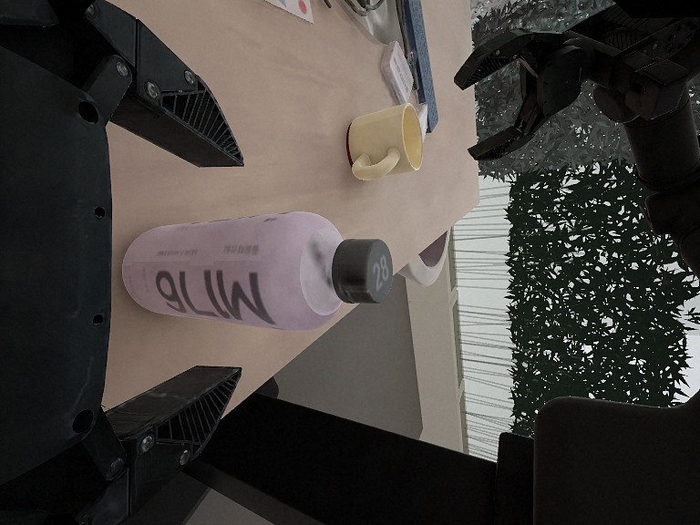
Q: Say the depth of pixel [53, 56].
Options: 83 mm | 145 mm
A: 83 mm
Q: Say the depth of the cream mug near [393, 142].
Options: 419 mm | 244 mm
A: 419 mm
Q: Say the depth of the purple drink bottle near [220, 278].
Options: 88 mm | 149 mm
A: 149 mm
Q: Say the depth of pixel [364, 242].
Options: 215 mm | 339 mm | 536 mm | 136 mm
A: 136 mm
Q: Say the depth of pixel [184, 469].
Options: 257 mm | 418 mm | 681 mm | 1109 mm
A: 681 mm
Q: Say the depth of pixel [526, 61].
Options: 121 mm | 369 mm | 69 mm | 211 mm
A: 369 mm
